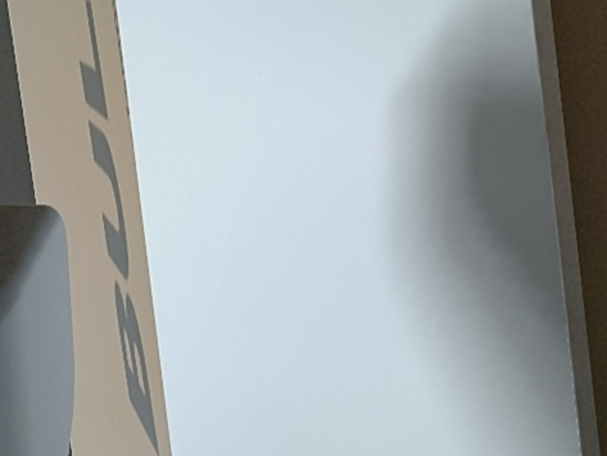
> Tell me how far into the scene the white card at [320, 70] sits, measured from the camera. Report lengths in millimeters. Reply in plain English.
The white card at [320, 70] appears at a camera distance of 88 mm.
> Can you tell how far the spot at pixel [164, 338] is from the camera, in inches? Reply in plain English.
The range from the camera to the spot at pixel [164, 338] is 6 in.
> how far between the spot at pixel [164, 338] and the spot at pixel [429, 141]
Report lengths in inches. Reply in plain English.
distance from the spot at pixel [164, 338] to the spot at pixel [429, 141] is roughly 3 in
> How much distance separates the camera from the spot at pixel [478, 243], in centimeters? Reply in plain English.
The spot at pixel [478, 243] sits 7 cm from the camera.
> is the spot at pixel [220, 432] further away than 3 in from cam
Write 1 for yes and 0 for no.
1
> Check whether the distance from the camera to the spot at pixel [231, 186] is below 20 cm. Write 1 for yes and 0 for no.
1
